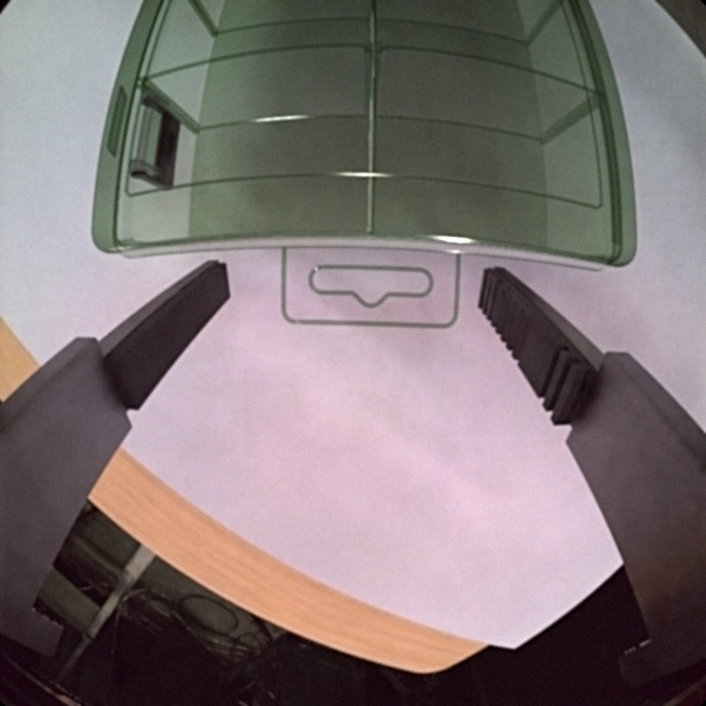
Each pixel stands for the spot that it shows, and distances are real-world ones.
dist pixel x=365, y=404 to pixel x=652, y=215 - 0.185 m
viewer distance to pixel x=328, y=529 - 0.163 m
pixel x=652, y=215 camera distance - 0.123 m
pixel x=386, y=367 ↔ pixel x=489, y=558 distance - 0.138 m
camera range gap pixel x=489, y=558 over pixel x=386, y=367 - 0.024 m
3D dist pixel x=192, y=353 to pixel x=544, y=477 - 0.189 m
